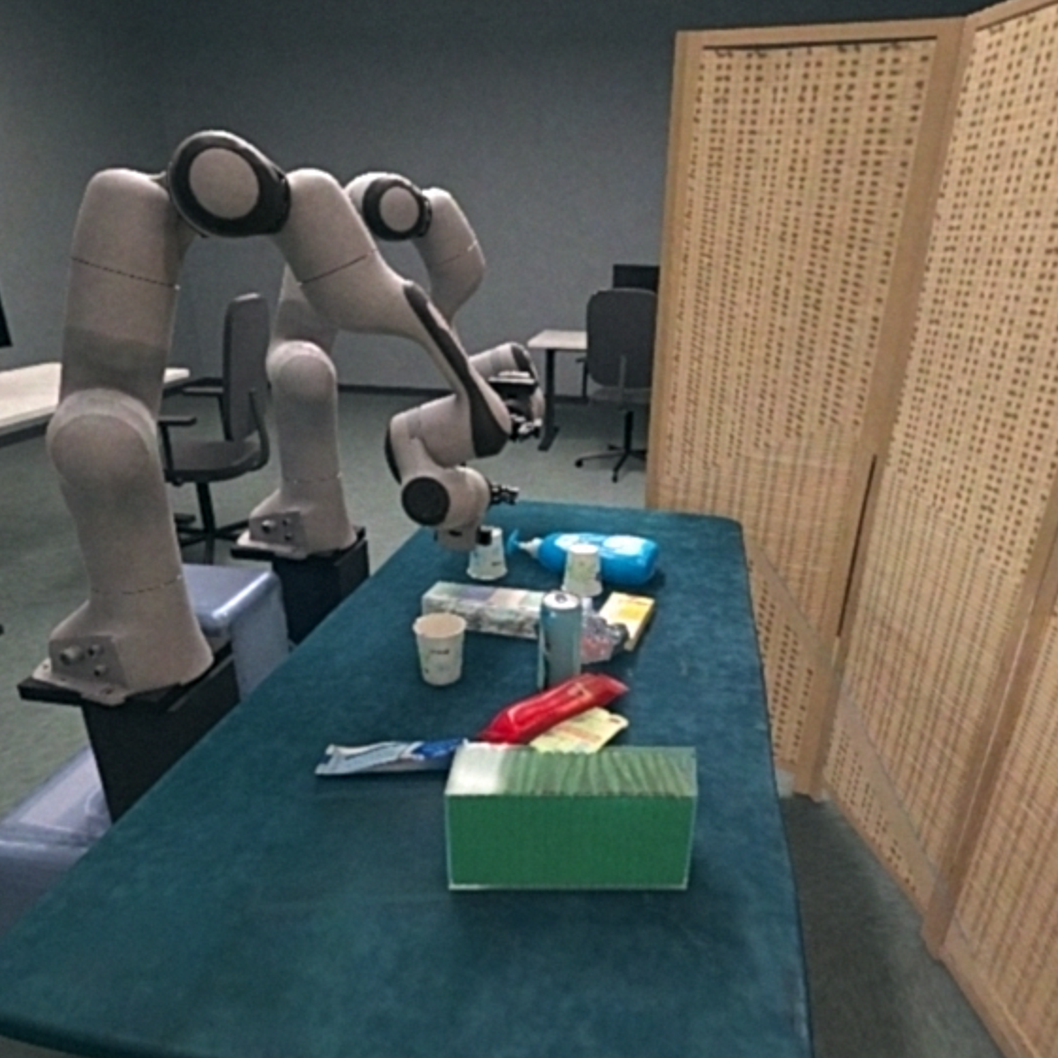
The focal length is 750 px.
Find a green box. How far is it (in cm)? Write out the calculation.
Pixel: (579, 800)
Opposite edges: (445, 816), (695, 816)
Apparent size = 695 - 445 = 250 px
Actual size ≈ 23.2 cm
Depth = focal length × actual size / apparent size = 750 × 23.2 / 250 = 69.6 cm
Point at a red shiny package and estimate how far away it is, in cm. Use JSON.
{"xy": [606, 689], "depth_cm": 100.9}
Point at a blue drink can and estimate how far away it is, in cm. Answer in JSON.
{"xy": [553, 630], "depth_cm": 99.1}
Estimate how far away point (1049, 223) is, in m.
1.17
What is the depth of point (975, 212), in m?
1.31
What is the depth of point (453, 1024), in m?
0.60
